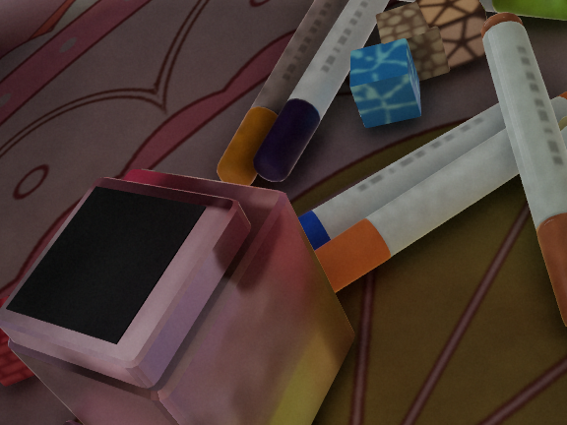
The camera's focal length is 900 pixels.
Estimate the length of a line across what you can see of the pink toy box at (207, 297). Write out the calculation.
Actual size: about 8.6 cm
Opposite edges: (9, 297), (336, 297)
Size in the image = 336 - 9 = 327 px
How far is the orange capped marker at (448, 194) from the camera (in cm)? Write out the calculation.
Actual size: about 1.4 cm
Opposite edges: (435, 173), (460, 211)
Size in the image = sqrt((460 - 435)^2 + (211 - 173)^2) = 45 px
Depth = focal length * actual size / size in the image = 900 * 1.4 / 45 = 28.0 cm
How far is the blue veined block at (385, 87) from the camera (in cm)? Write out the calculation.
Actual size: about 2.7 cm
Opposite edges: (375, 45), (393, 121)
Size in the image = sqrt((393 - 375)^2 + (121 - 45)^2) = 78 px
Depth = focal length * actual size / size in the image = 900 * 2.7 / 78 = 31.2 cm
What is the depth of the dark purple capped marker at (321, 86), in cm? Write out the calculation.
Actual size: about 1.4 cm
Opposite edges: (302, 75), (335, 95)
Size in the image = sqrt((335 - 302)^2 + (95 - 75)^2) = 39 px
Depth = focal length * actual size / size in the image = 900 * 1.4 / 39 = 32.3 cm
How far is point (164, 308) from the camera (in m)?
0.19
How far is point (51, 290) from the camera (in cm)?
21.0
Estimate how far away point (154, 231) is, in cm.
21.0
